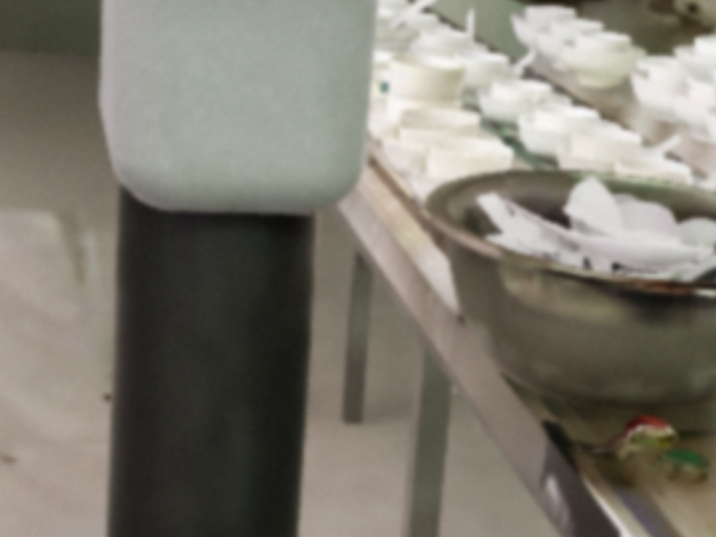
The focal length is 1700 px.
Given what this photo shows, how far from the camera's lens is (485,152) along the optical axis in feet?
4.659

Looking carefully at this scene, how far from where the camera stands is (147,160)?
1.002m

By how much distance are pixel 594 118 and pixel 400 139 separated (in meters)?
0.380

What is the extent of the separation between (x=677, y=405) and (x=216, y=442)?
0.303 m

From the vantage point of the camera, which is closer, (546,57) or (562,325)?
(562,325)

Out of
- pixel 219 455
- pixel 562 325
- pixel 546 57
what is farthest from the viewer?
pixel 546 57

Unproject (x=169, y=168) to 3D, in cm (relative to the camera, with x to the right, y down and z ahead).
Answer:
(-10.9, -5.8, 100.1)

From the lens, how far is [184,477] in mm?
1104

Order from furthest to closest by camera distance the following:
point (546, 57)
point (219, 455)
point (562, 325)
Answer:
point (546, 57)
point (219, 455)
point (562, 325)

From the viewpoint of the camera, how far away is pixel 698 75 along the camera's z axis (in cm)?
182.2

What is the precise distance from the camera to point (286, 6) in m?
0.986

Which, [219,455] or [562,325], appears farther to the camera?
[219,455]

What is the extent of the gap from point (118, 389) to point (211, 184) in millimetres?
183

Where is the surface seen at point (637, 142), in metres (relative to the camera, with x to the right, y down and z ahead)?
(0.279, -0.127, 1.688)

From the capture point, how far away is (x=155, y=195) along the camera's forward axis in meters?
1.015

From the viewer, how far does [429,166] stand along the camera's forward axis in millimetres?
1383

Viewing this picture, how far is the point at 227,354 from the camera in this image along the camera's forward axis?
108.3 centimetres

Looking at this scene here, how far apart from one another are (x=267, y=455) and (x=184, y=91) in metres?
0.260

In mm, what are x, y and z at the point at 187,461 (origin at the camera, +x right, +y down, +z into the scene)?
(-108, 123, 1101)

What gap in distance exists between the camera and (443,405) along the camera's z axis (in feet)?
6.355

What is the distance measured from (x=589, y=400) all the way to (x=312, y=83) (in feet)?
0.803

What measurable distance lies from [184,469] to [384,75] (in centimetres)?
73.6

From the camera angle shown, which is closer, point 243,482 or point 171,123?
point 171,123
